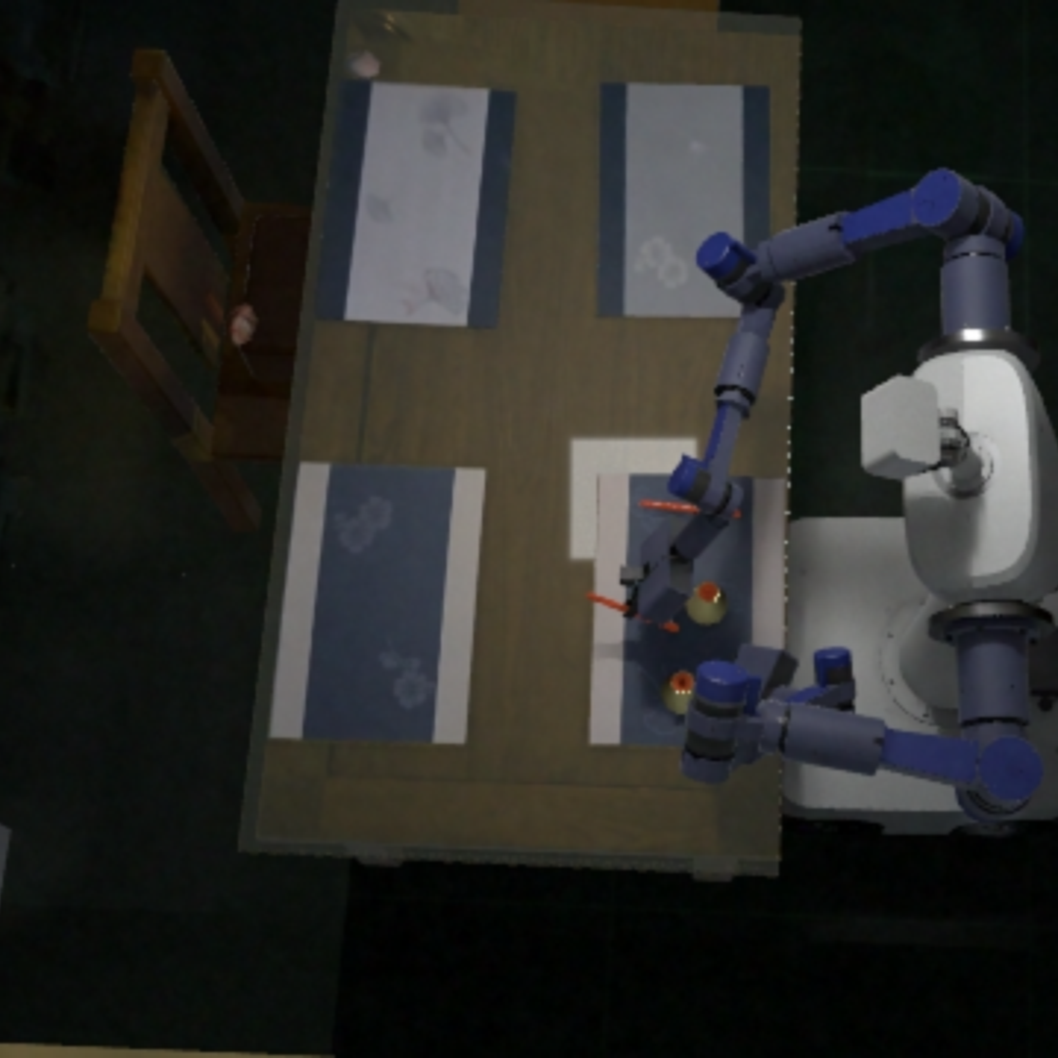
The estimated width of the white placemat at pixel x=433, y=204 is 0.31 m.
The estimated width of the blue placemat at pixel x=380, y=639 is 0.31 m.
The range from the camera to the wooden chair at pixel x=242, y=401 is 3.45 m.
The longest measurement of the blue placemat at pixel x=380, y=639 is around 0.45 m.
